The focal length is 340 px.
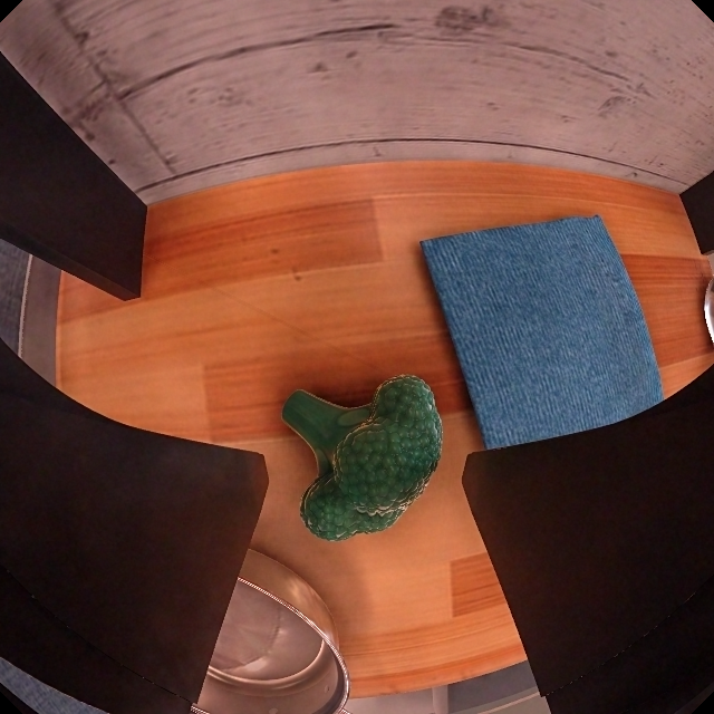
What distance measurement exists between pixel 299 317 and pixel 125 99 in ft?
0.330

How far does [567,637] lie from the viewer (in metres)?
0.035

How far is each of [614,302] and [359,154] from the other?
12.7 centimetres

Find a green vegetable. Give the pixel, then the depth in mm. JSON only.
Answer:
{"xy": [397, 463], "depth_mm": 81}

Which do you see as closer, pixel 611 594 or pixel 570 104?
pixel 611 594

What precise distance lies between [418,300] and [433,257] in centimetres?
1.7

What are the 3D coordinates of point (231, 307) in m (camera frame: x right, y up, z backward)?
(-0.048, 0.019, -0.121)

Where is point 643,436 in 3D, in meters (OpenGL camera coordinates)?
(0.035, -0.010, -0.030)

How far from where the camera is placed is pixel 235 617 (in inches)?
4.15

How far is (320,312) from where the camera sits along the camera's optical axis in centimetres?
12.2

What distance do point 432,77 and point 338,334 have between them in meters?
0.097

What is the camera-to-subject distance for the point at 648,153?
0.104m

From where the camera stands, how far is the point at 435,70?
0.258ft

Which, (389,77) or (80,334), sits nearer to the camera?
(389,77)

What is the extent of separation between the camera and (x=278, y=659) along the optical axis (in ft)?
0.338

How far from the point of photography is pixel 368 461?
0.269 feet

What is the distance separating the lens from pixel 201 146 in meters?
0.100
